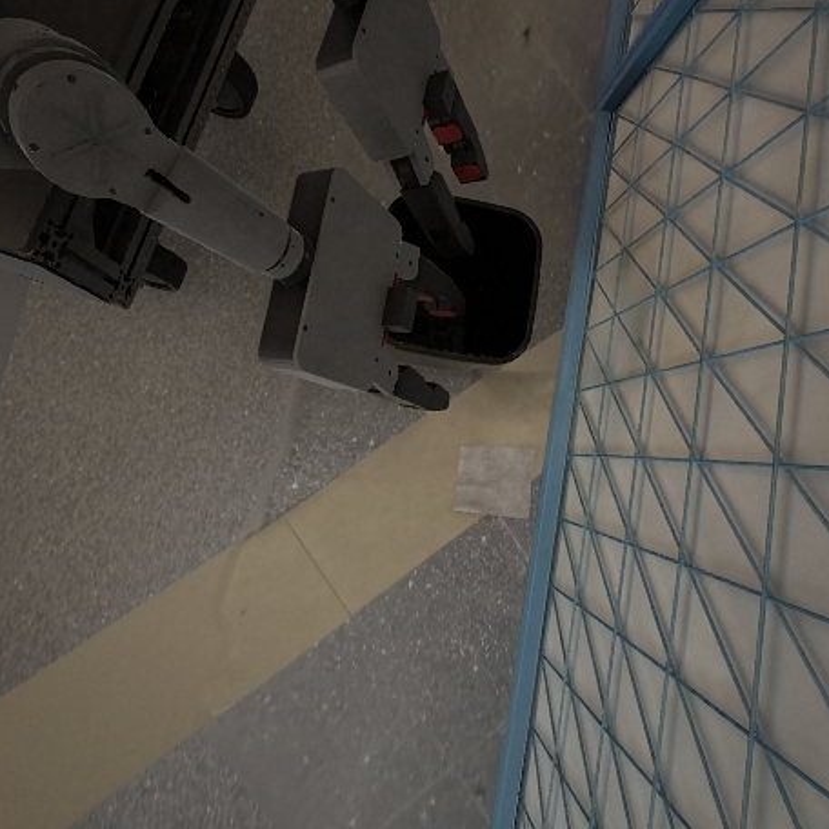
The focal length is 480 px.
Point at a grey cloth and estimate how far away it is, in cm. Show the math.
Pixel: (491, 471)
Edge pixels: (456, 475), (530, 483)
Size in the image = √((530 - 456)² + (483 - 475)²) = 74 px
Physical size ≈ 13.5 cm
Depth = focal length · physical size / size in the image = 480 · 13.5 / 74 = 87.6 cm
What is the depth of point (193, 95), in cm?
57.6
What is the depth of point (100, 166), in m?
0.260
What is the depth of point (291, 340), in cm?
38.1
